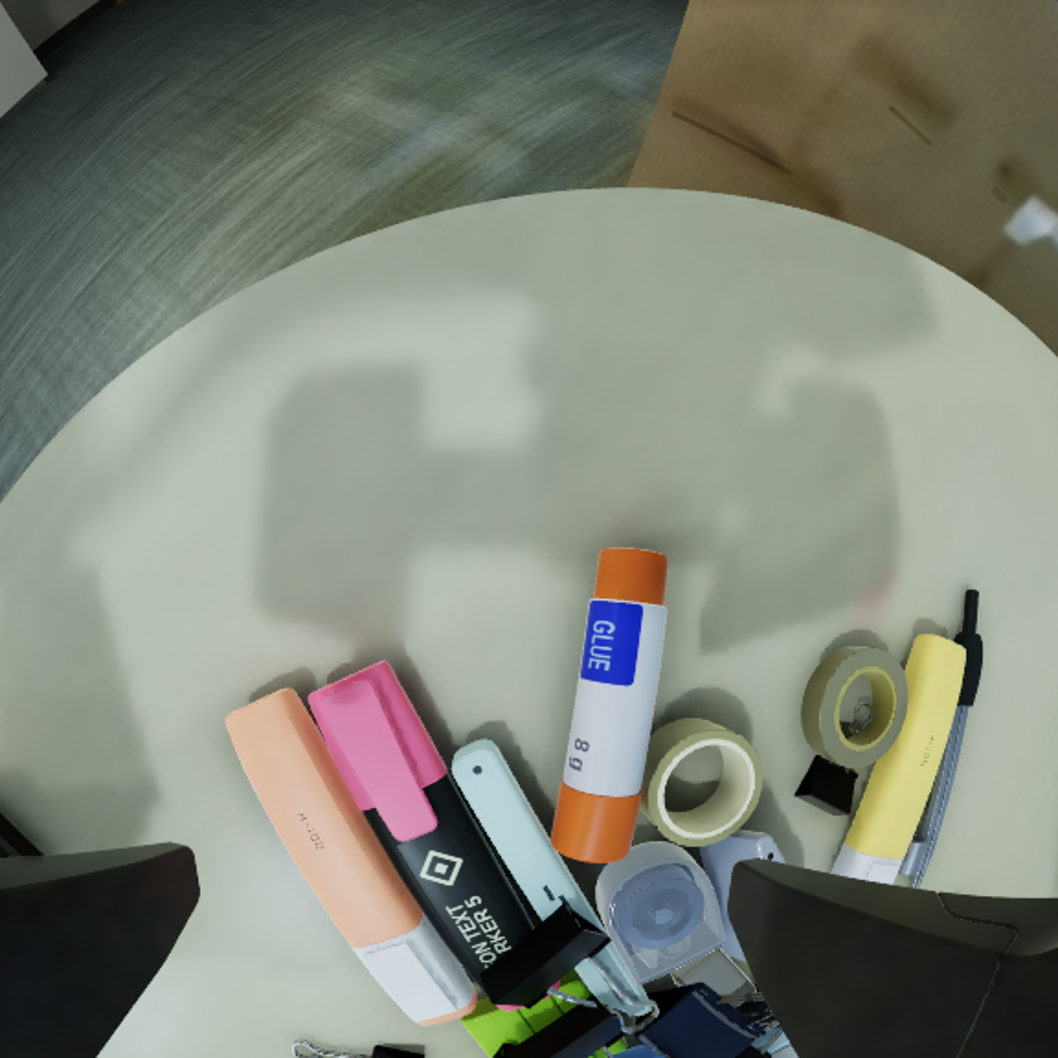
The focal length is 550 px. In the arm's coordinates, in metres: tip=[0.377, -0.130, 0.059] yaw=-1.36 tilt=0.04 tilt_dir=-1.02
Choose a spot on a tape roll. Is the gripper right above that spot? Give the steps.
Tape roll: at (722, 821)
Going straight down, the gripper lands at: (465, 792)
Error right in the image ~ 0.069 m
Error up in the image ~ -0.013 m
Image right, in the arm's axes = (cos(yaw), sin(yaw)) = (cos(-1.36), sin(-1.36)) = (0.209, -0.978)
Image up, in the arm's axes = (-sin(yaw), cos(yaw)) = (0.978, 0.209)
Move = error right * image right + error up * image up = 0.069 * (0.209, -0.978) + (-0.013) * (0.978, 0.209) = (0.002, -0.070) m
New position = tip + move = (0.377, -0.130) + (0.002, -0.070) = (0.379, -0.200) m
Distance to move = sqrt(0.002**2 + (-0.070)**2) = 0.070 m
Lined up (within 0.02 m)? 0.070 >= 0.02, so no
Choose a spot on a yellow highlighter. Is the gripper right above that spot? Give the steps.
Yellow highlighter: at (935, 691)
Going straight down, the gripper lands at: (465, 792)
Error right in the image ~ 0.149 m
Error up in the image ~ 0.014 m
Image right, in the arm's axes = (cos(yaw), sin(yaw)) = (cos(-1.36), sin(-1.36)) = (0.209, -0.978)
Image up, in the arm's axes = (-sin(yaw), cos(yaw)) = (0.978, 0.209)
Move = error right * image right + error up * image up = 0.149 * (0.209, -0.978) + 0.014 * (0.978, 0.209) = (0.045, -0.143) m
New position = tip + move = (0.377, -0.130) + (0.045, -0.143) = (0.422, -0.273) m
Distance to move = sqrt(0.045**2 + (-0.143)**2) = 0.150 m
Lined up (within 0.02 m)? 0.150 >= 0.02, so no
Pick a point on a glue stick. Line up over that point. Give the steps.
Glue stick: at (625, 651)
Going straight down, the gripper lands at: (465, 792)
Error right in the image ~ 0.039 m
Error up in the image ~ 0.037 m
Image right, in the arm's axes = (cos(yaw), sin(yaw)) = (cos(-1.36), sin(-1.36)) = (0.209, -0.978)
Image up, in the arm's axes = (-sin(yaw), cos(yaw)) = (0.978, 0.209)
Move = error right * image right + error up * image up = 0.039 * (0.209, -0.978) + 0.037 * (0.978, 0.209) = (0.044, -0.030) m
New position = tip + move = (0.377, -0.130) + (0.044, -0.030) = (0.421, -0.160) m
Distance to move = sqrt(0.044**2 + (-0.030)**2) = 0.053 m
Already lined up (within 0.02 m)? 0.053 >= 0.02, so no
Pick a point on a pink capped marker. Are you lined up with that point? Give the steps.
Pink capped marker: at (482, 919)
Going straight down, the gripper lands at: (465, 792)
Error right in the image ~ 0.004 m
Error up in the image ~ -0.038 m
Image right, in the arm's axes = (cos(yaw), sin(yaw)) = (cos(-1.36), sin(-1.36)) = (0.209, -0.978)
Image up, in the arm's axes = (-sin(yaw), cos(yaw)) = (0.978, 0.209)
Move = error right * image right + error up * image up = 0.004 * (0.209, -0.978) + (-0.038) * (0.978, 0.209) = (-0.036, -0.012) m
New position = tip + move = (0.377, -0.130) + (-0.036, -0.012) = (0.341, -0.142) m
Distance to move = sqrt((-0.036)**2 + (-0.012)**2) = 0.038 m
Lined up (within 0.02 m)? 0.038 >= 0.02, so no
